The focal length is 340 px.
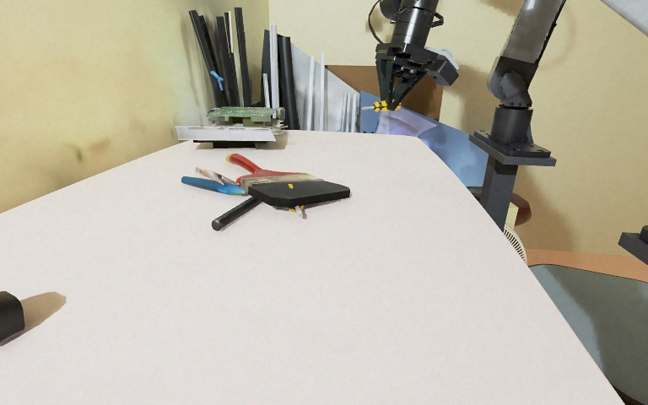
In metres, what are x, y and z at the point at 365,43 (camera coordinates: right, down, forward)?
(0.163, -0.622, 1.347)

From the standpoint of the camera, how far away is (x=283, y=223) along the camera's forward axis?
33.1cm

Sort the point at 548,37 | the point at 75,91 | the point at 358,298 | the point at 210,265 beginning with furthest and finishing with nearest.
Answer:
the point at 548,37 → the point at 75,91 → the point at 210,265 → the point at 358,298

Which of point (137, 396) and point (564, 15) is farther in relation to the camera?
point (564, 15)

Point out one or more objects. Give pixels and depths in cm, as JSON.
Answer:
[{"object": "metal chassis", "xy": [242, 137], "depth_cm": 55.8}, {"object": "leaning black pipe", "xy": [287, 43], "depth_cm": 101.9}, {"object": "paint brush", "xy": [278, 184], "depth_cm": 38.3}, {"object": "metal tweezers", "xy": [207, 172], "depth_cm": 43.8}]

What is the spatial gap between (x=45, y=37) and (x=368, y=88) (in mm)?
898

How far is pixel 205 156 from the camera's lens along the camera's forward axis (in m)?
0.568

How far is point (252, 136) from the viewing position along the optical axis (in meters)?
0.558

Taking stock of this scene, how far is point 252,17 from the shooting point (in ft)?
3.823

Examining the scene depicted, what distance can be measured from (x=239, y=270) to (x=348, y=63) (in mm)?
1291

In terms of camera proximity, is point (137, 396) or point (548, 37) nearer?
point (137, 396)

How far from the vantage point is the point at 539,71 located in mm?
1312

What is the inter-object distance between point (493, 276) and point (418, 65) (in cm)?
41.5

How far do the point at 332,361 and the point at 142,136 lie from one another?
590 mm

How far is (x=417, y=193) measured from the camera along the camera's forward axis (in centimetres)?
41.7

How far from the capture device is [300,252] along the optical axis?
278 millimetres

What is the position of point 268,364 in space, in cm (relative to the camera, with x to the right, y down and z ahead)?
(-2.8, 8.1, 17.3)

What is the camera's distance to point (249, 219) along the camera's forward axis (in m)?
0.336
